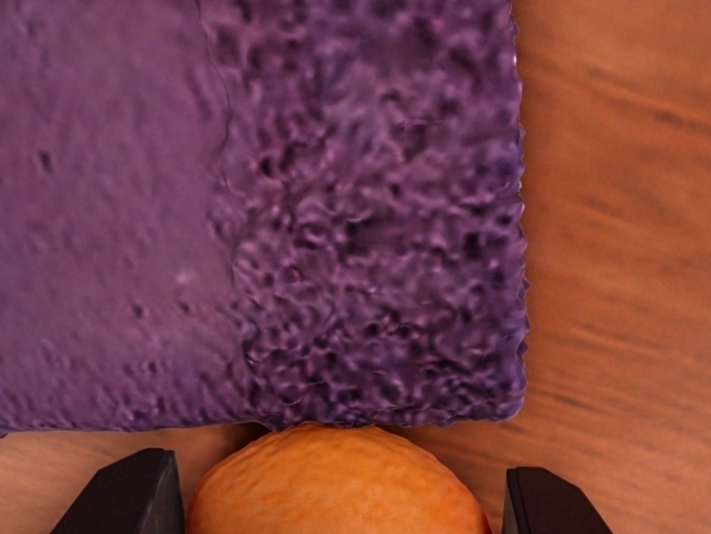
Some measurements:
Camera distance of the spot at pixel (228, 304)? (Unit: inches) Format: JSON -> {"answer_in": 4.4}
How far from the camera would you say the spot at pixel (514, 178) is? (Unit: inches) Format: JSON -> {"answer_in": 4.1}
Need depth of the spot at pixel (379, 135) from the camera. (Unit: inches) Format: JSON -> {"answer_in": 3.9}
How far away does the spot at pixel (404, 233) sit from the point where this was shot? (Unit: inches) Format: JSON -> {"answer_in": 4.2}
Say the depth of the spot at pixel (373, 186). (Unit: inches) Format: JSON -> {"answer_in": 4.1}
